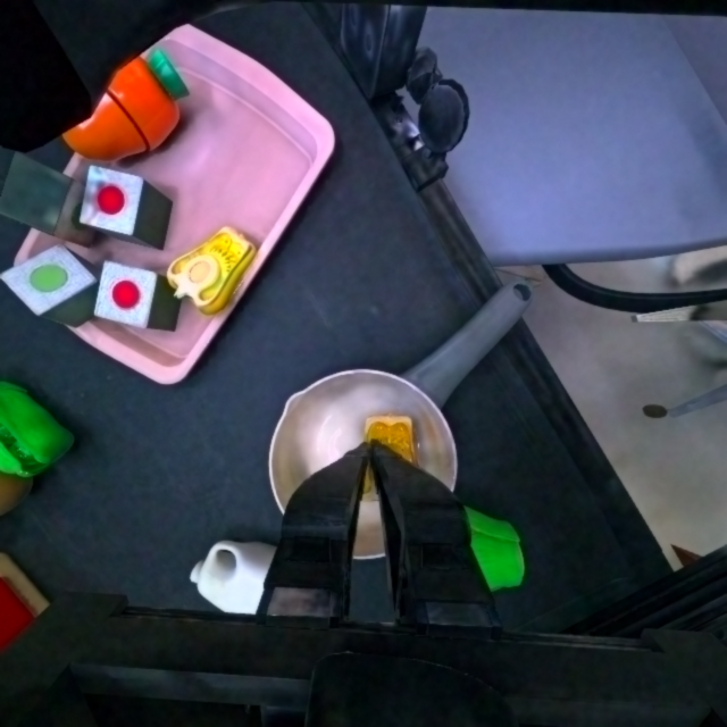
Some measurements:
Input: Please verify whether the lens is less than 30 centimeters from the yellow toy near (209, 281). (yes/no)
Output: Yes
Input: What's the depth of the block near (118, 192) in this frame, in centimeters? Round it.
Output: 14 centimeters from the camera.
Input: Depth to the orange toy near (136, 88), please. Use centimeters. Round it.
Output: 13 centimeters, roughly.
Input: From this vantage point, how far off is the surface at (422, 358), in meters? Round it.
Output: About 0.17 meters.
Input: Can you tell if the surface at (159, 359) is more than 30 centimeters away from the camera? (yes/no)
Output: No
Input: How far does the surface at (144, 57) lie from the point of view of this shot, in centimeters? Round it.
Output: It's about 15 centimeters away.
